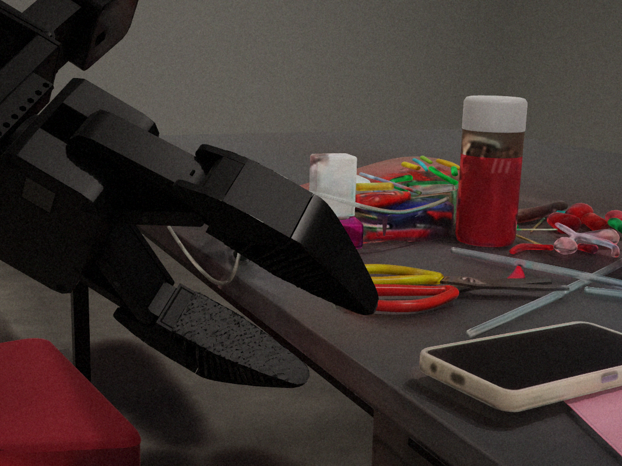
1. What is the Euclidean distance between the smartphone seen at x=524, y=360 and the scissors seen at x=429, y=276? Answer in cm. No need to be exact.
It's about 23 cm.
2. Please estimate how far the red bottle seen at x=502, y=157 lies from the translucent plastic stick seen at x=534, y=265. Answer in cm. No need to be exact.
The distance is about 14 cm.
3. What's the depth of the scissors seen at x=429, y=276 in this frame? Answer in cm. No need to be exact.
The camera is 75 cm from the scissors seen at x=429, y=276.
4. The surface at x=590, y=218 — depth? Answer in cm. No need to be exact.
About 102 cm.
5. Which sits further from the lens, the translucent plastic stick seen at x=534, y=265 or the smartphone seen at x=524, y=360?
The translucent plastic stick is further.
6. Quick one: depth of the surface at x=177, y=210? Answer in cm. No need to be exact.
34 cm from the camera.
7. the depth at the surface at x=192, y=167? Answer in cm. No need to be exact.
It's about 35 cm away.
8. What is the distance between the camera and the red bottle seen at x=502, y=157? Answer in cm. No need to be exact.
I'd say 90 cm.
